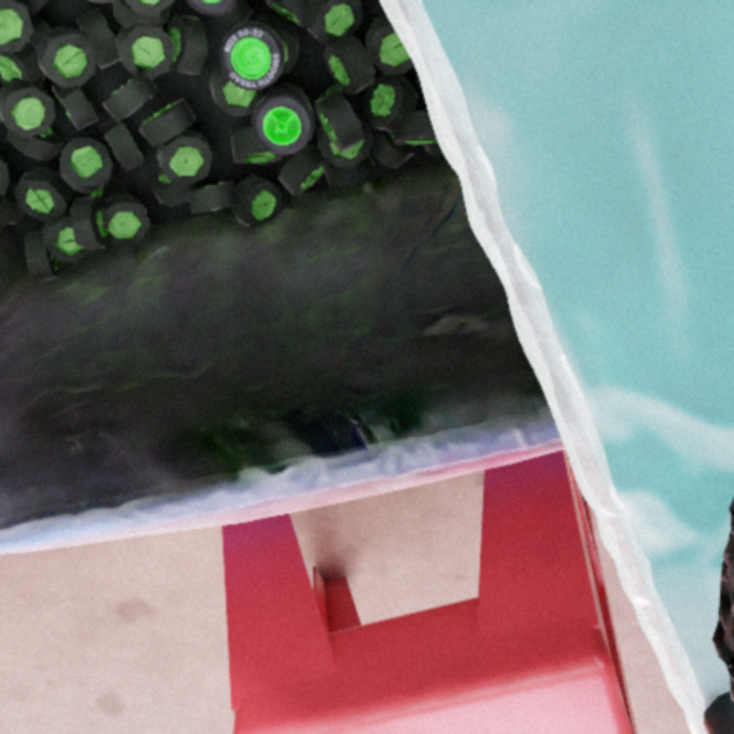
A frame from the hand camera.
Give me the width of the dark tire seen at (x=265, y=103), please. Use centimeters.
about 5 cm
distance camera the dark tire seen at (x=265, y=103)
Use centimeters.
about 70 cm
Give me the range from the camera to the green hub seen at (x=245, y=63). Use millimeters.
about 685 mm
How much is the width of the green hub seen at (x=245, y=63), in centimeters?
about 3 cm
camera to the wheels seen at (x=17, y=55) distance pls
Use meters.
about 0.75 m
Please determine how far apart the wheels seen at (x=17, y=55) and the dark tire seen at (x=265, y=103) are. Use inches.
about 9 in
